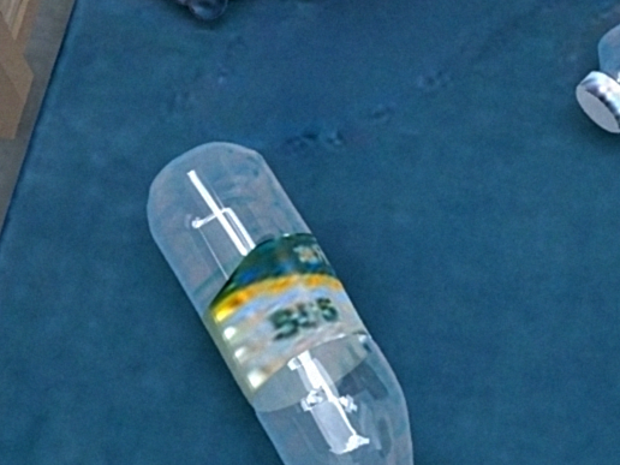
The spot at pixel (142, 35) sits 114.0 cm from the camera.
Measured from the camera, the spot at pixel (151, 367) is 107.0 cm away.
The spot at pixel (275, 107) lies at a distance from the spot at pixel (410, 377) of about 16.5 cm.
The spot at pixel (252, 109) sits 111.8 cm from the camera.
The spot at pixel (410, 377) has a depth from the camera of 105.6 cm.
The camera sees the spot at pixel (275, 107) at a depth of 111.7 cm.
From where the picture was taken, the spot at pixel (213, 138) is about 111.4 cm away.
